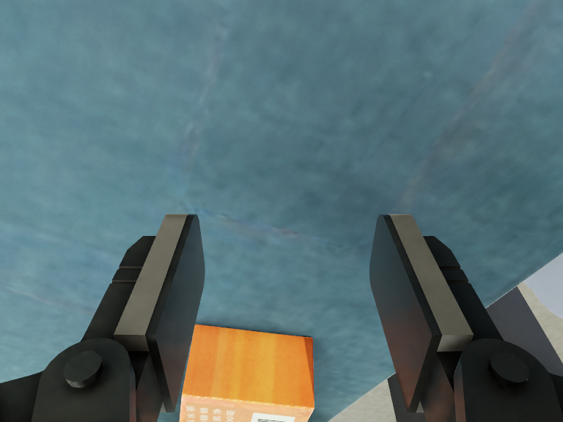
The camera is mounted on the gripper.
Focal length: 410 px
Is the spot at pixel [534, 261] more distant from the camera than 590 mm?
no
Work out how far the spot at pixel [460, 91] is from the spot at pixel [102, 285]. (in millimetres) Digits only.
243
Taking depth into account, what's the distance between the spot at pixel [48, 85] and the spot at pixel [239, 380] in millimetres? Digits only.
207
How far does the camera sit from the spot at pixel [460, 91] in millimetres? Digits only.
189
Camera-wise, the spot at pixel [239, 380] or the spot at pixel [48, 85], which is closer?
spot at pixel [48, 85]
